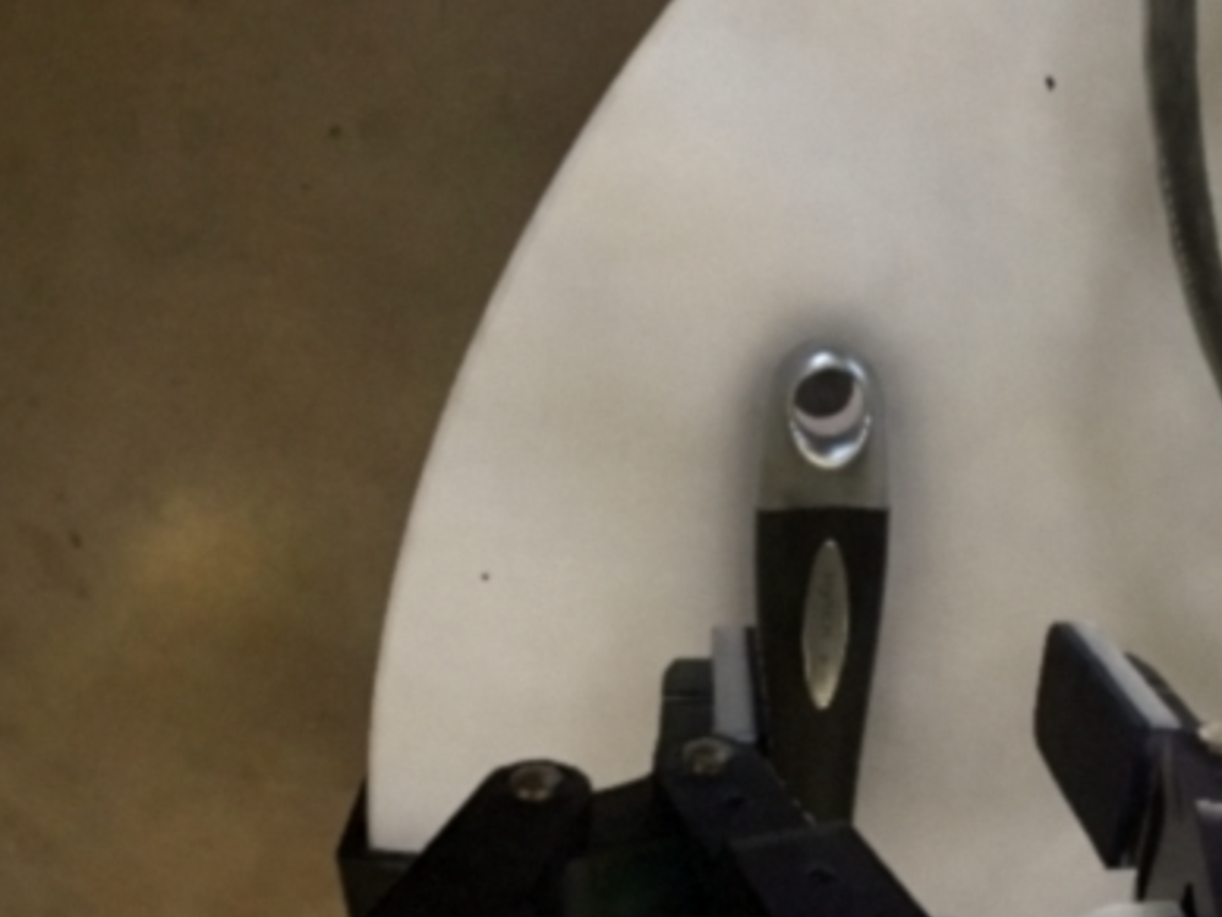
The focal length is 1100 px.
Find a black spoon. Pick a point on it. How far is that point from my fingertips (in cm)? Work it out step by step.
Where the fingertips would meet: pixel (896, 674), depth ≈ 16.5 cm
Black spoon: pixel (804, 628), depth ≈ 23.0 cm
Ahead = object depth - fingertip depth = 23.0 - 16.5 = 6.5 cm
Right of the fingertips ≈ -0.6 cm
Down from the fingertips ≈ 0.0 cm
Distance = √(ahead² + right² + down²) = √(6.5² + (-0.6)² + 0.0²) = 6.5 cm
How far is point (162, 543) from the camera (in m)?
1.08
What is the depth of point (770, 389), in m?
0.22
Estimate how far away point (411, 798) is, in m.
0.29
